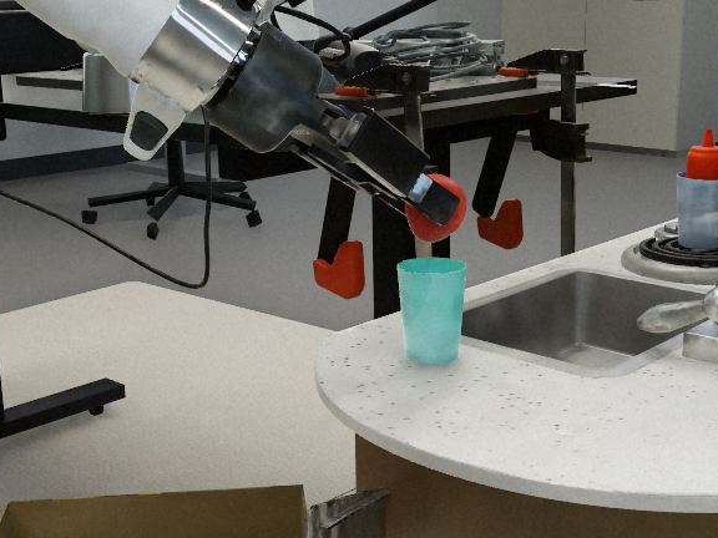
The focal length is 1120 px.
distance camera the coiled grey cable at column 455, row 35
129.3 cm.

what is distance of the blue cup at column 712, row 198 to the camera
99.3 cm.

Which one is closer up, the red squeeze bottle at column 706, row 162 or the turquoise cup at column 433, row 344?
The turquoise cup.

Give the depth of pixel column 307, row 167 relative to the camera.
107.8 cm.

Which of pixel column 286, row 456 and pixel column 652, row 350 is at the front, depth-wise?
Pixel column 652, row 350.

